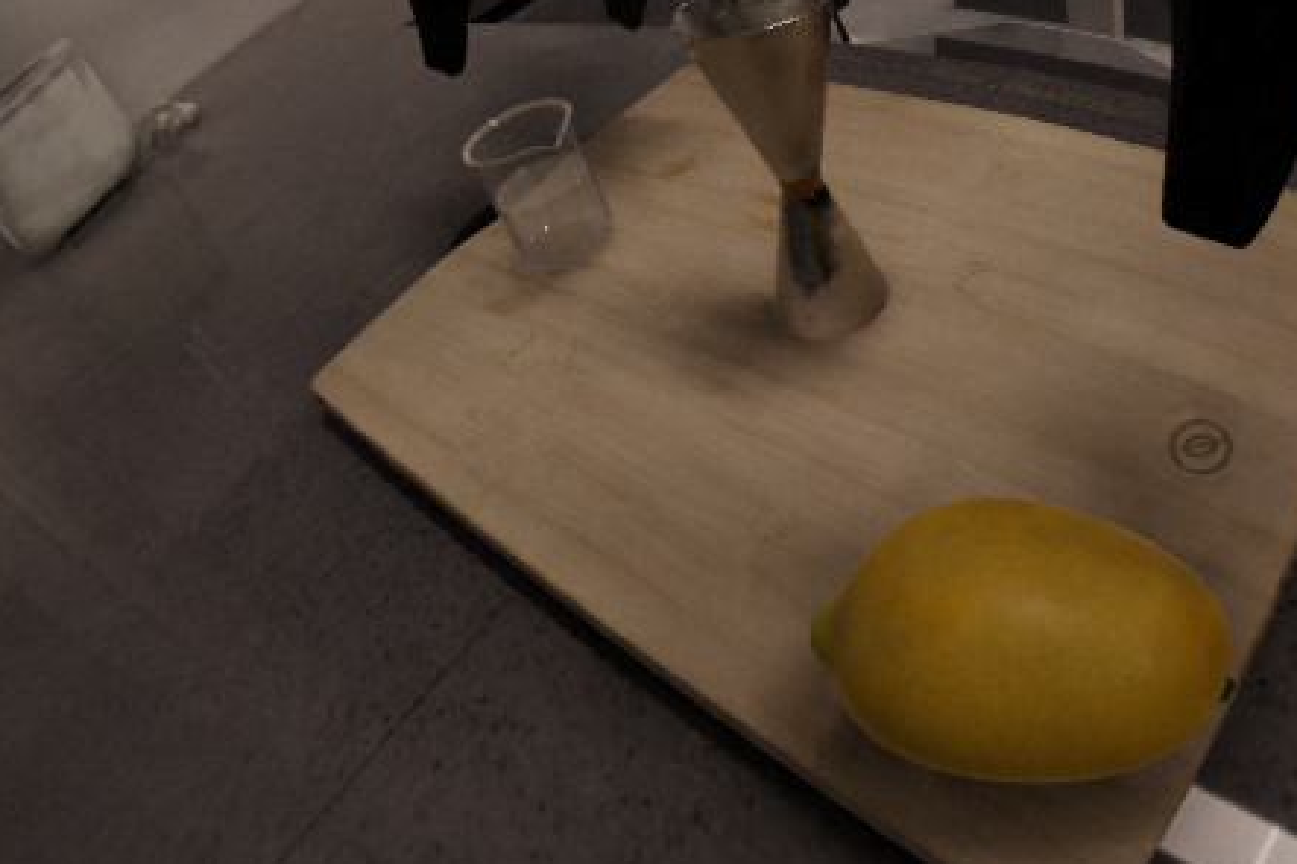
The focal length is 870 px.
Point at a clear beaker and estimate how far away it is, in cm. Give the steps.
Position in the image: (548, 235)
Edges: (494, 210), (587, 163)
Apparent size = √((587 - 494)² + (210 - 163)²) = 104 px
Actual size ≈ 4.2 cm
Distance from the camera = focal length · actual size / apparent size = 870 · 4.2 / 104 = 35.1 cm
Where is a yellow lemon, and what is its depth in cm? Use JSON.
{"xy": [950, 625], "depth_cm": 14.7}
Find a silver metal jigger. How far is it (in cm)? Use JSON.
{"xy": [756, 36], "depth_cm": 20.4}
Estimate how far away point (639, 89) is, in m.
0.499
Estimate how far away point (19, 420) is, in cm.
50.8
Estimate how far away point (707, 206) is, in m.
0.361
